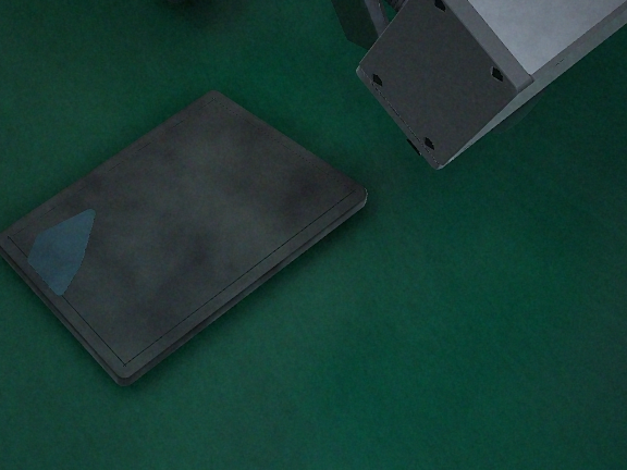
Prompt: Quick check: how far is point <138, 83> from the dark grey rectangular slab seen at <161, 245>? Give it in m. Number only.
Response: 0.079

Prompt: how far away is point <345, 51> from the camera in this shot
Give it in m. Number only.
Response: 0.808

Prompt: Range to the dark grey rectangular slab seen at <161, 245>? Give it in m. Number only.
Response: 0.753

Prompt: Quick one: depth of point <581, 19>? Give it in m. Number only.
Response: 0.574

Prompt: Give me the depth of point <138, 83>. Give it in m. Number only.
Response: 0.794

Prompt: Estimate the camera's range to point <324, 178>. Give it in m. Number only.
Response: 0.771

